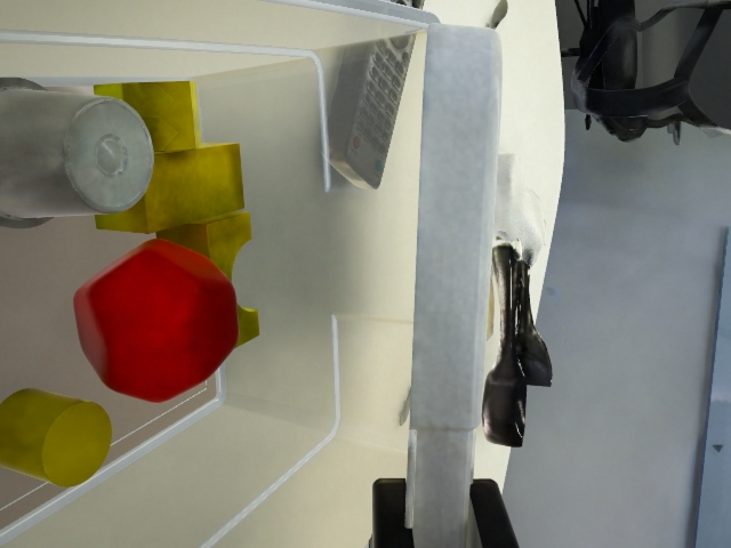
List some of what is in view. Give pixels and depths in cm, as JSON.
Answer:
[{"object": "short yellow cylinder", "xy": [53, 452], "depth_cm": 23.5}, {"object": "red toy", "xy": [157, 336], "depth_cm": 24.4}]

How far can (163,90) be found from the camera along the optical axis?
260 mm

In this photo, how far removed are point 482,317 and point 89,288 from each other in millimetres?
173

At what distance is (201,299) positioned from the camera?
25.3 cm

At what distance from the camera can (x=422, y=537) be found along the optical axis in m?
0.135

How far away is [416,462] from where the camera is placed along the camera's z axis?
0.131m

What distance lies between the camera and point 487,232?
0.395ft

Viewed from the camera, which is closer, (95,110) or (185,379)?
(95,110)

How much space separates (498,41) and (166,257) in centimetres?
16.8

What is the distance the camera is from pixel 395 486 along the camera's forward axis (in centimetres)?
14.6

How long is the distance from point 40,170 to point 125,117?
32 millimetres

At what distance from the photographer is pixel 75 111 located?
212 millimetres

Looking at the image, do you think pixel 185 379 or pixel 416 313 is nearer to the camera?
pixel 416 313

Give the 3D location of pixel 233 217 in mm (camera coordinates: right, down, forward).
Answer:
(-57, -24, 306)

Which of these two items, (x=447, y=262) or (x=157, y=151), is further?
(x=157, y=151)

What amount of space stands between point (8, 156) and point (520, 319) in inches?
25.14

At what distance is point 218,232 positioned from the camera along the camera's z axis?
29.8 cm

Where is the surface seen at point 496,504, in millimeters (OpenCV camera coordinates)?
(26, 45, 139)
